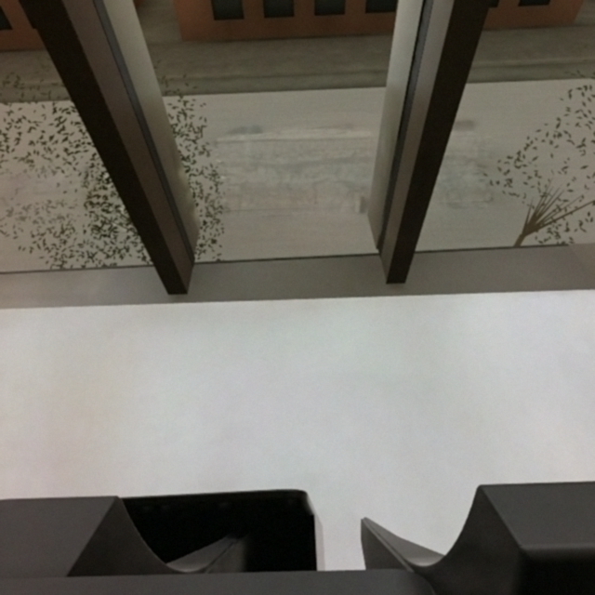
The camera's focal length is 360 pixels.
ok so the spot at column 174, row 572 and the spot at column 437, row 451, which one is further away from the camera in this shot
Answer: spot at column 437, row 451
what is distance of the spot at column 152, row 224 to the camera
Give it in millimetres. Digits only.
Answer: 1018
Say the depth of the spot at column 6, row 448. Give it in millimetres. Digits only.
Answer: 313
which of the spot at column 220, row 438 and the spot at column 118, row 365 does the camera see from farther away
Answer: spot at column 118, row 365
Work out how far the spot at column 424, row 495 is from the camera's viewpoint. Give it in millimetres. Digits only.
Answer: 280
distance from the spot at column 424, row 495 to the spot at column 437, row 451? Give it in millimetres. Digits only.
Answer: 37
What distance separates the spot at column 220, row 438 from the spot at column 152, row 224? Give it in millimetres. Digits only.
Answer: 850
